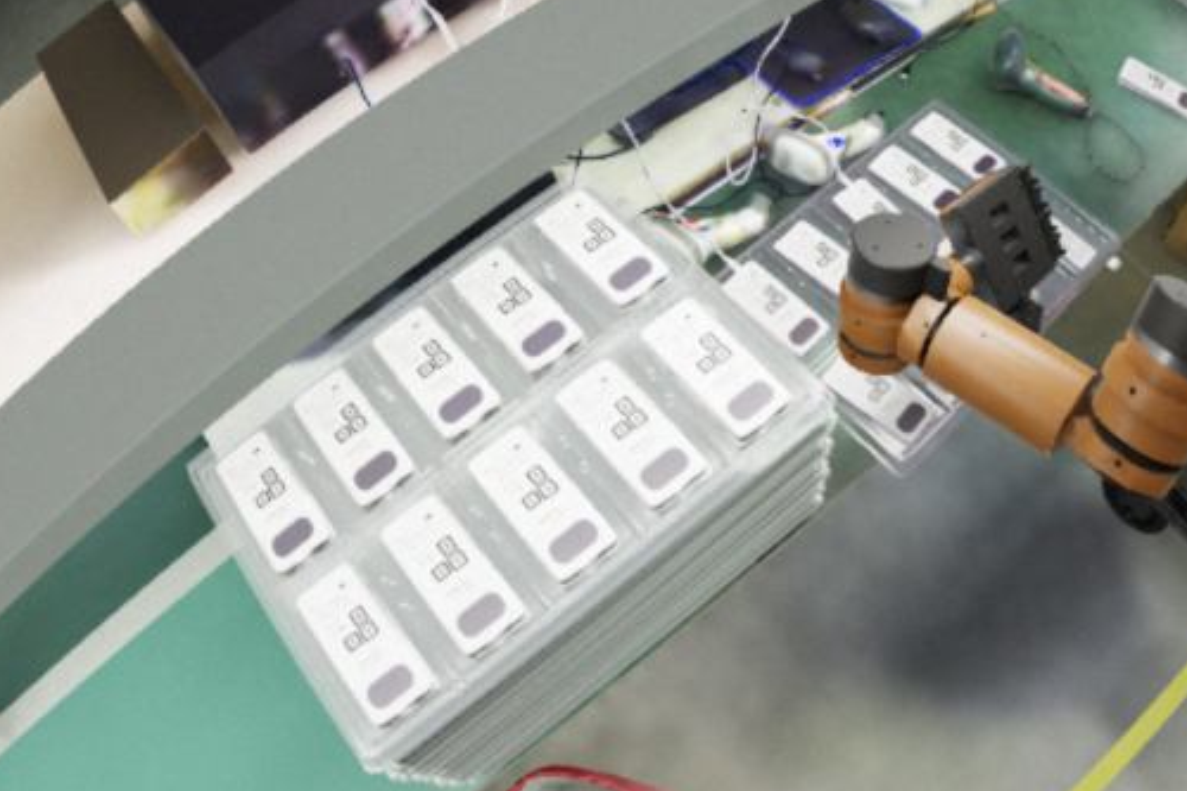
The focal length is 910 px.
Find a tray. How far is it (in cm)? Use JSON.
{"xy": [447, 697], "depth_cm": 70.1}
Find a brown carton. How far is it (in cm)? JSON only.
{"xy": [119, 74], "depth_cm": 76.0}
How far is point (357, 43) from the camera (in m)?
0.755
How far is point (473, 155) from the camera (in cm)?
38.4
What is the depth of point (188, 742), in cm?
102.0
